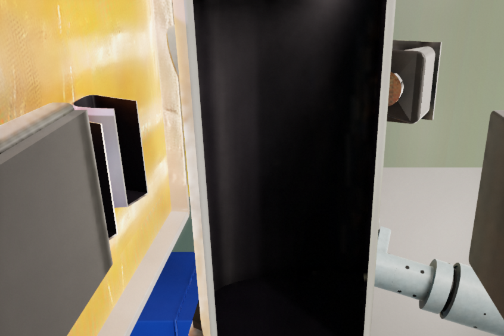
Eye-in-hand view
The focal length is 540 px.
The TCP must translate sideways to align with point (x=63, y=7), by 14 cm to the left.
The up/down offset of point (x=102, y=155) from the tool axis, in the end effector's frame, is 5 cm down.
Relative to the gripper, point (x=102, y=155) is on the left.
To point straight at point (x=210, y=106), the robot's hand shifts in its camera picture up.
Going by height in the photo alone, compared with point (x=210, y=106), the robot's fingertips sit lower.
